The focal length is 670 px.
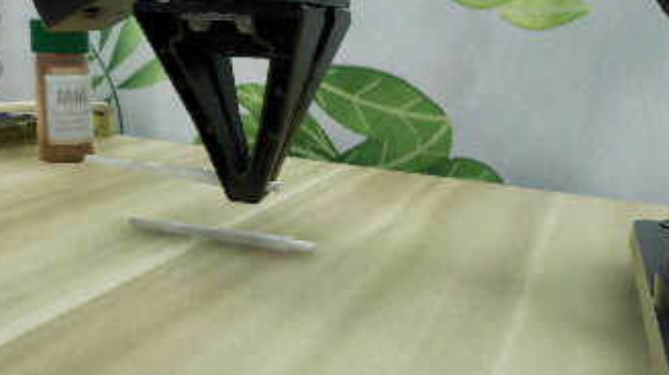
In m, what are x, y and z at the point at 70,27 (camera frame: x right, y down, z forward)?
(-0.112, -0.068, 0.283)

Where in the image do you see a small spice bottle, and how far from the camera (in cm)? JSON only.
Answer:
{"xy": [60, 111], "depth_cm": 42.8}

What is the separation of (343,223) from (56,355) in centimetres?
17.0

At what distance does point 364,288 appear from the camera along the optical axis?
25.6 cm

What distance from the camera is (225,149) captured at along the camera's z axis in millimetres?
259

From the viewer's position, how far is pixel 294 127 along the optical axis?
261 millimetres

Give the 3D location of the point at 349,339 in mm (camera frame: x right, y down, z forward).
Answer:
(5, 49, 214)

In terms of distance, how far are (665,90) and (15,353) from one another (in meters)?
0.366

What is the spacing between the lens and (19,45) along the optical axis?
545 mm

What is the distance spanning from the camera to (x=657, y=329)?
0.617 ft

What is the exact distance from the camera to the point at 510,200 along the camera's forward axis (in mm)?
397

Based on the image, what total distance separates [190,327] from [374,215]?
15.7 cm

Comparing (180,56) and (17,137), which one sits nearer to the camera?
(180,56)

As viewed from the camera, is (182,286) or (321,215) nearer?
(182,286)

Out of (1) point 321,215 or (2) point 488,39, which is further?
(2) point 488,39

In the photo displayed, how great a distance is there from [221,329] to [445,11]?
11.27 inches

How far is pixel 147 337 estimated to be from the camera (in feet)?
0.685

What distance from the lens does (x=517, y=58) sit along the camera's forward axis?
42.3 cm
